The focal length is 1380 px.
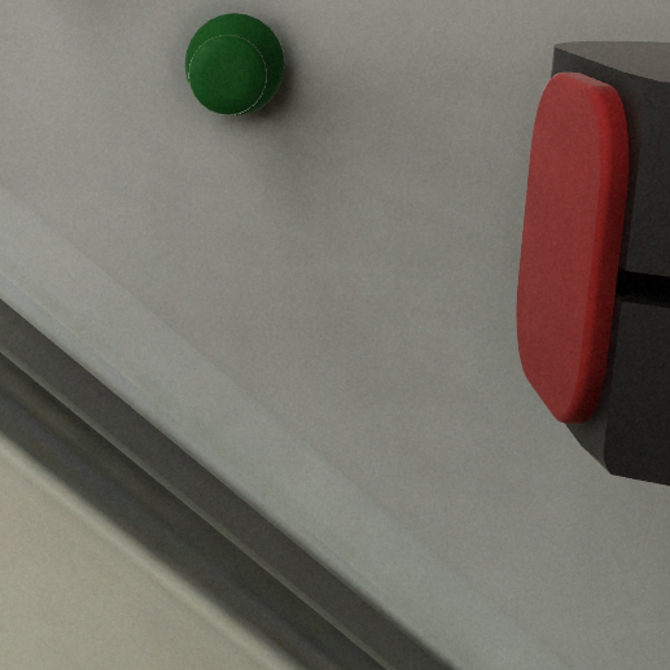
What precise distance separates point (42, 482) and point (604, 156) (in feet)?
0.518

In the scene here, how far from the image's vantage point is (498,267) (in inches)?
9.00

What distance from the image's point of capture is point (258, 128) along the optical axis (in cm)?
22.2

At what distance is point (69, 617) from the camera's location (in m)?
0.267

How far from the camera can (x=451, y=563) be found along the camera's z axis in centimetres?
24.3

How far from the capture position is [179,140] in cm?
22.2

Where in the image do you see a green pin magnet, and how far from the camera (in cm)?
(219, 66), 19.8 cm

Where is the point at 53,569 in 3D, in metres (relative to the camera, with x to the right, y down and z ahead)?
(-0.055, 0.046, 0.264)

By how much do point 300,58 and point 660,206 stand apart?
10.2 centimetres

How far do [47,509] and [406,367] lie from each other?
0.078 m

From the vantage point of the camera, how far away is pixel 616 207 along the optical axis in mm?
132

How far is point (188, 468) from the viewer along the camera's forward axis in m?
0.231

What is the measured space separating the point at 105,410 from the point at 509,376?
68mm

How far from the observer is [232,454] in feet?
0.775

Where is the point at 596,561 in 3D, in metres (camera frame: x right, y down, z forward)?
(0.046, 0.040, 0.243)
